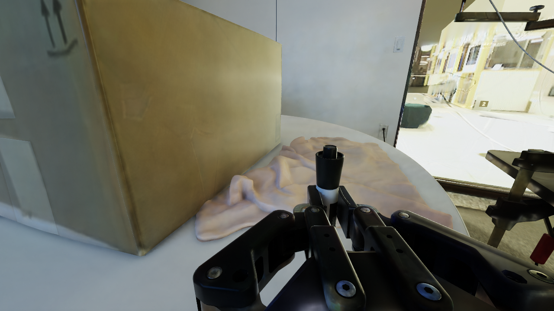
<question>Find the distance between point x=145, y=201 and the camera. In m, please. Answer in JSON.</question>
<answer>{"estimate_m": 0.227}</answer>
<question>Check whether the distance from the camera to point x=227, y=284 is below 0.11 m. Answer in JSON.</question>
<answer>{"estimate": true}</answer>
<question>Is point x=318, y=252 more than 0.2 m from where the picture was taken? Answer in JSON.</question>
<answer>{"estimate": false}</answer>
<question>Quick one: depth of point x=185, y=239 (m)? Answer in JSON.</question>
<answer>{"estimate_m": 0.258}</answer>
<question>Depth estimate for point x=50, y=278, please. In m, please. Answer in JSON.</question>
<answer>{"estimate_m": 0.208}</answer>
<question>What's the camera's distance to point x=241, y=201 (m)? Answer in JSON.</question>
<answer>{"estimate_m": 0.324}</answer>
